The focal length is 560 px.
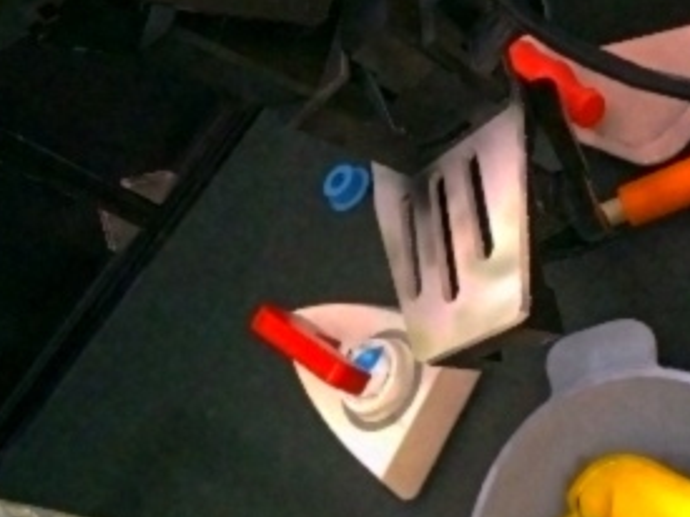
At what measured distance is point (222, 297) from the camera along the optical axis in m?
0.45

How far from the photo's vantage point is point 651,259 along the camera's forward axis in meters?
0.23

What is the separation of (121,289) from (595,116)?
414 millimetres

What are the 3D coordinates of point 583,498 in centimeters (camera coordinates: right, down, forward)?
(8.1, 8.2, 18.0)

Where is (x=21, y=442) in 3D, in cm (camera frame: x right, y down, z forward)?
(-22.7, 13.8, 53.9)

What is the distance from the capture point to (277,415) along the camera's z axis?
0.35 m

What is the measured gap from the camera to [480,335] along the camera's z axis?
0.14 m

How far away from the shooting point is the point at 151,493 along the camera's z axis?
40.0cm

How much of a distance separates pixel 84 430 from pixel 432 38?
437 mm

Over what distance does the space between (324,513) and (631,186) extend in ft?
0.71

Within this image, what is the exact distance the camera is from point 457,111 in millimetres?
156

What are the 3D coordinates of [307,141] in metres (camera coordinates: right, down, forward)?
(-0.022, -0.093, 0.468)

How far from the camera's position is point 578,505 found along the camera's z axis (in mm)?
190

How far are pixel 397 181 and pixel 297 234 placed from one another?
0.23m

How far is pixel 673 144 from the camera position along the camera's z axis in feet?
0.74

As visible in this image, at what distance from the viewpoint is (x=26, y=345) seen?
1.786 feet

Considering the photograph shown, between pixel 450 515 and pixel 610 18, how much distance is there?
21.6cm

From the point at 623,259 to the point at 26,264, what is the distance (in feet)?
1.49
